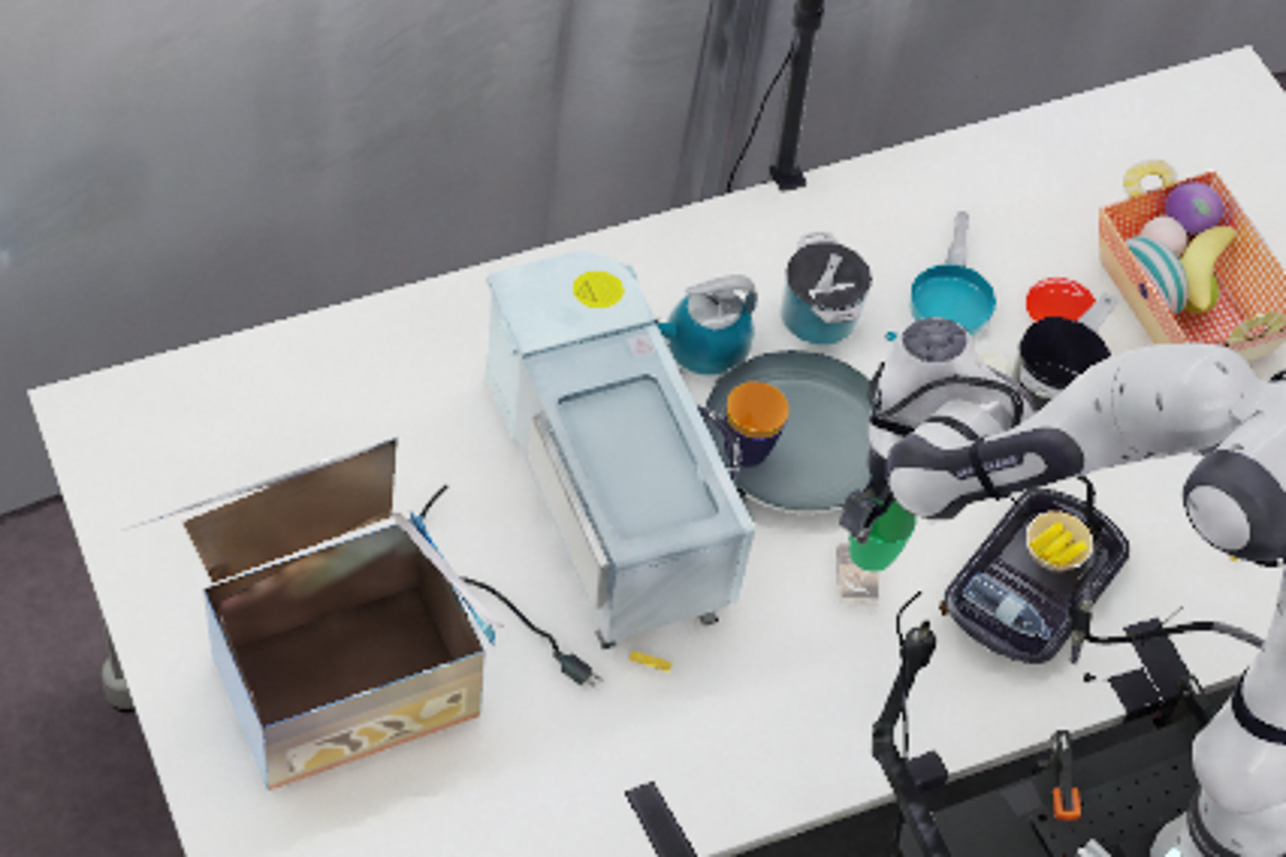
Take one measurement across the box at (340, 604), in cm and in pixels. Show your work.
Physical size ~ 31.2 cm
Opposite edges: (214, 665), (443, 556)
Size in the image = sqrt((443 - 214)**2 + (665 - 556)**2) = 254 px
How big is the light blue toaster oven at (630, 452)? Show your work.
Physical size ~ 49.8 cm
Opposite edges: (547, 259), (705, 627)
Size in the image = sqrt((705 - 547)**2 + (627 - 259)**2) = 400 px
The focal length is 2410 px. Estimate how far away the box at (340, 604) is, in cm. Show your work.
Depth = focal length * physical size / size in the image = 2410 * 31.2 / 254 = 296.0 cm
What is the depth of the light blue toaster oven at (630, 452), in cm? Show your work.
Depth = focal length * physical size / size in the image = 2410 * 49.8 / 400 = 300.0 cm
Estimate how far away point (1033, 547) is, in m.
3.015
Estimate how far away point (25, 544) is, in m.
3.957
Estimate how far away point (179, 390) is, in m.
3.165
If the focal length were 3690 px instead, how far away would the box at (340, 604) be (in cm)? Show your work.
Depth = focal length * physical size / size in the image = 3690 * 31.2 / 254 = 453.3 cm
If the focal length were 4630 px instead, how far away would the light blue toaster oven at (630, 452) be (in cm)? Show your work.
Depth = focal length * physical size / size in the image = 4630 * 49.8 / 400 = 576.4 cm
